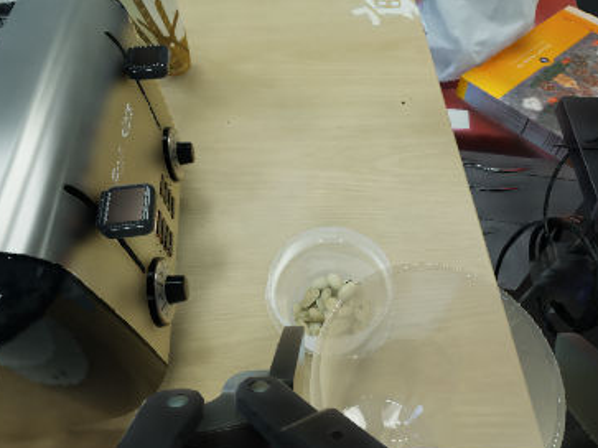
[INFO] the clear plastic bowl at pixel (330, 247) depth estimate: 34 cm.
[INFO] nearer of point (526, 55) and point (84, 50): Point (84, 50).
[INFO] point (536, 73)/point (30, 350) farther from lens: Point (536, 73).
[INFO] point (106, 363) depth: 26 cm.
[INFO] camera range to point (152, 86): 38 cm.
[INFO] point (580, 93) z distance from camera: 70 cm.
